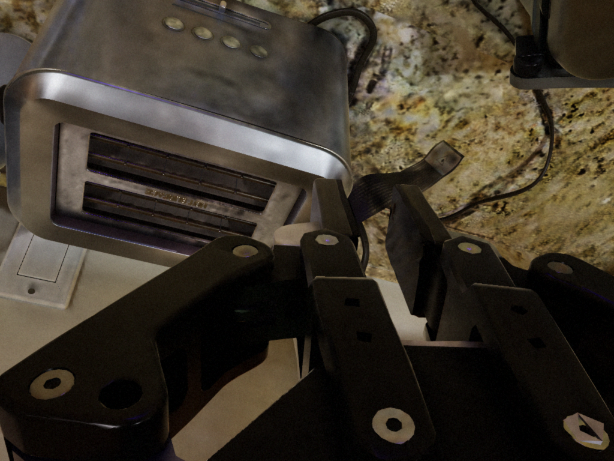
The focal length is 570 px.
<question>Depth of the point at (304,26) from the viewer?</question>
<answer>Around 523 millimetres.</answer>
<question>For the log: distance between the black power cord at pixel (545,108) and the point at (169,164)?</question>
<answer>Around 407 millimetres.</answer>
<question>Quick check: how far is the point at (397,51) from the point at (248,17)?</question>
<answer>Around 161 millimetres.</answer>
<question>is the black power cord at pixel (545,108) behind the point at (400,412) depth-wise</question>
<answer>Yes.</answer>
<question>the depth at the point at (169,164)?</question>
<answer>Around 485 millimetres.</answer>
